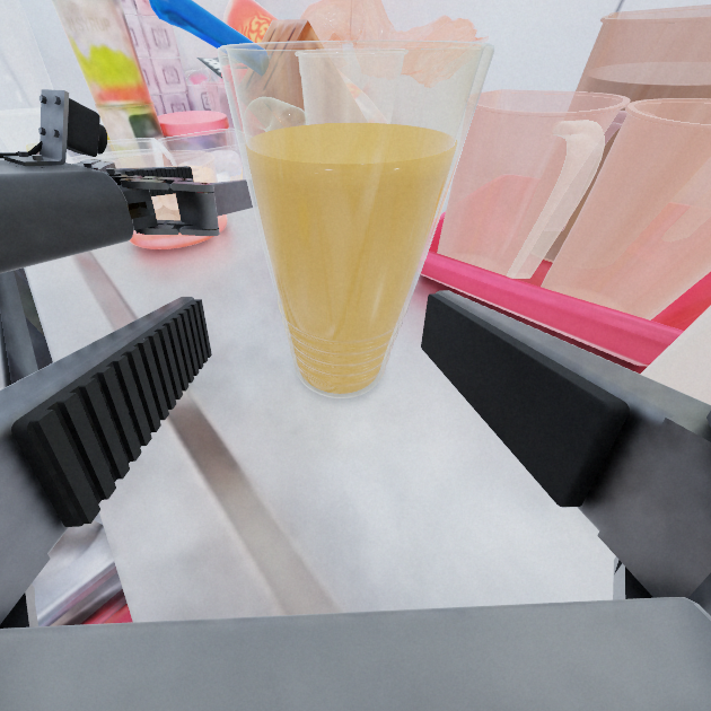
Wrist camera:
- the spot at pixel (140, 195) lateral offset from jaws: Left by 106 millimetres
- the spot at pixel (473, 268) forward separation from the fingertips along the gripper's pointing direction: 124 millimetres
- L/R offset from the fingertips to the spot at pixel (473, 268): Right by 129 millimetres
